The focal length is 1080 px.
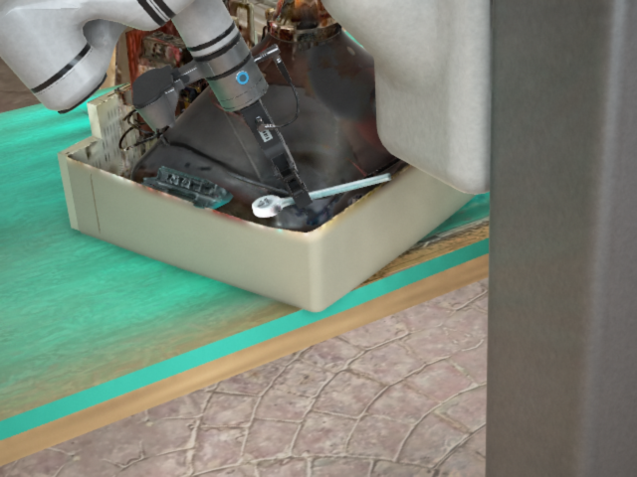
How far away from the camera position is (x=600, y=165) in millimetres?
913

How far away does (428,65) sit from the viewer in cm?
103.9

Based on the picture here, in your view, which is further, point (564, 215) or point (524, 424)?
point (524, 424)

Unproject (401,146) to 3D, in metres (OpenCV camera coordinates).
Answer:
(0.087, -0.097, 1.134)

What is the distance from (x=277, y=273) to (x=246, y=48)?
0.276m

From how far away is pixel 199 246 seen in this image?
1.344 meters

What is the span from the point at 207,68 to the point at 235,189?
21.4cm

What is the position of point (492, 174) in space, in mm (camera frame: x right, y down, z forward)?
(168, -62, 1044)

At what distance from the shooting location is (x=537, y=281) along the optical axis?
3.381 ft

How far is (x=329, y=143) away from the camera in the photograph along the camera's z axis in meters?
1.327

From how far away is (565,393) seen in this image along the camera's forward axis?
1044 mm

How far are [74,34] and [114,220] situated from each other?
1.685 feet

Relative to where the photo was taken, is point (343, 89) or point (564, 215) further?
point (343, 89)

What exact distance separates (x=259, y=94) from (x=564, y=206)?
0.372 metres

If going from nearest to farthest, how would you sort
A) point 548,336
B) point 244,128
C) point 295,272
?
point 548,336
point 295,272
point 244,128

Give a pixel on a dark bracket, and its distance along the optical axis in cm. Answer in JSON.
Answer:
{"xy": [210, 192], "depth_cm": 130.7}

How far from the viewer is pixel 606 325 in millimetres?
988

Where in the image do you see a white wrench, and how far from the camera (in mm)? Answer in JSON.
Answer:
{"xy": [277, 203], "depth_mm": 1245}

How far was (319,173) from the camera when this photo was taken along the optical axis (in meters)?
1.310
